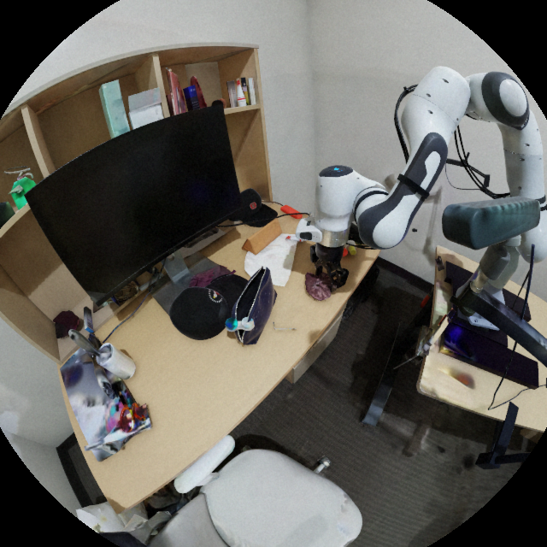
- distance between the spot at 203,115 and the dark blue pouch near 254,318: 20.6 in.
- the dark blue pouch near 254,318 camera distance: 19.2 in.
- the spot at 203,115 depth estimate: 16.9 in.
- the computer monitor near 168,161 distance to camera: 17.0 in.
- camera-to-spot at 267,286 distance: 21.7 in.
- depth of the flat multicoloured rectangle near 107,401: 15.5 in.
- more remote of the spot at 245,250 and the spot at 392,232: The spot at 245,250.
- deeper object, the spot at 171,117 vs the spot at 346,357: The spot at 346,357.
